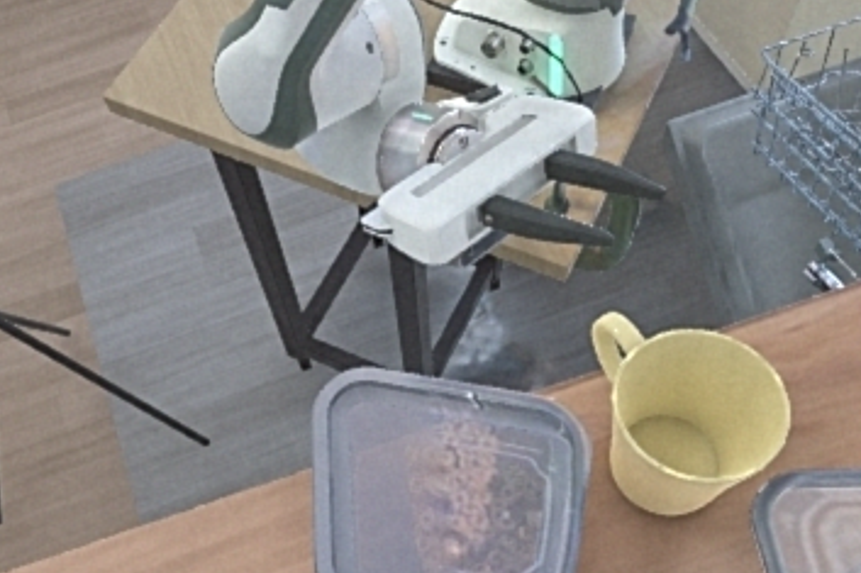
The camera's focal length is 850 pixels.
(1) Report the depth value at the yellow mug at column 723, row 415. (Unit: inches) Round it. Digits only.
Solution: 24
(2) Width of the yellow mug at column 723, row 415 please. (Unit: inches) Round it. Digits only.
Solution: 4
